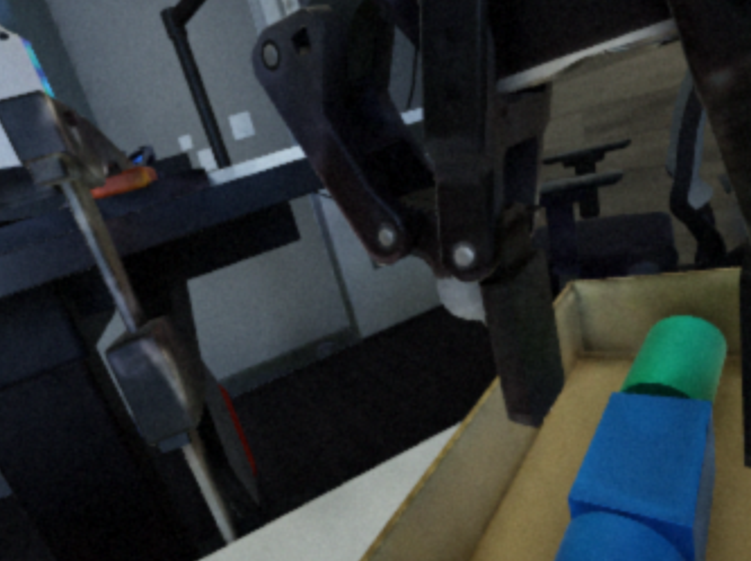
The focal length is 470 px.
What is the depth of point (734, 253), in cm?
108.4
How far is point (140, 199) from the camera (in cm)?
23.0
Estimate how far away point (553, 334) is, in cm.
11.3
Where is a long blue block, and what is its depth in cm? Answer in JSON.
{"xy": [641, 456], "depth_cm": 14.1}
